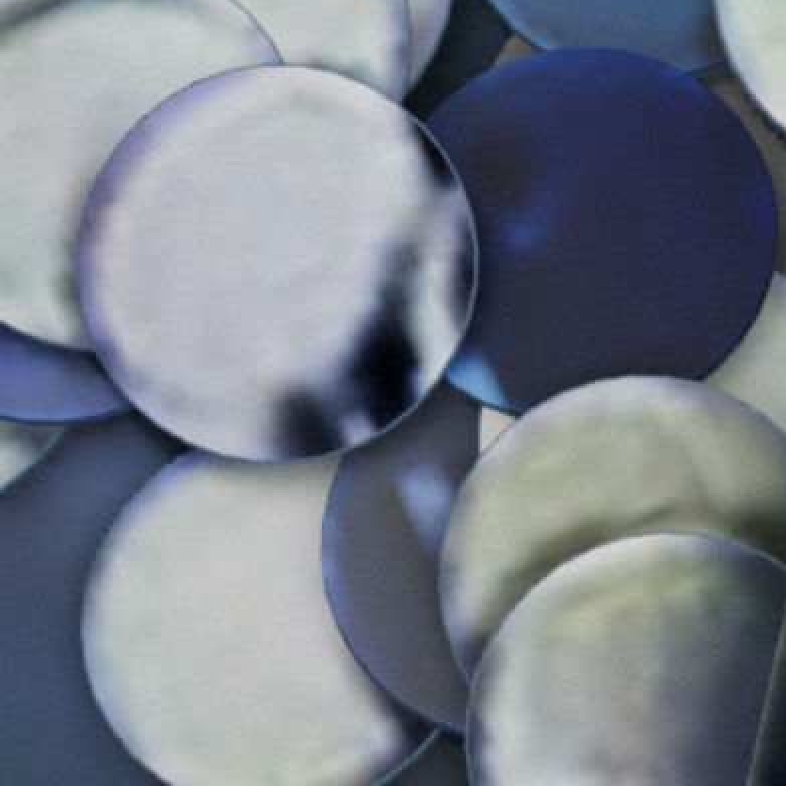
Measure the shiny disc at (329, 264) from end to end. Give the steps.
Real size ≈ 4.1 cm
Edges: (76, 264), (477, 264)
Size in pixels = 477 - 76 = 401 px
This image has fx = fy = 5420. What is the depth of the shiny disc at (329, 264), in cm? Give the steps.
Distance from the camera = focal length · real size / size in pixels = 5420 · 4.1 / 401 = 55.4 cm
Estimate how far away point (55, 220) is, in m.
0.560
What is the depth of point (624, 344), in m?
0.558
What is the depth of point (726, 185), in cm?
56.3
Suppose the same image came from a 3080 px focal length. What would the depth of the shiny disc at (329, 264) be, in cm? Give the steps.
Distance from the camera = focal length · real size / size in pixels = 3080 · 4.1 / 401 = 31.5 cm
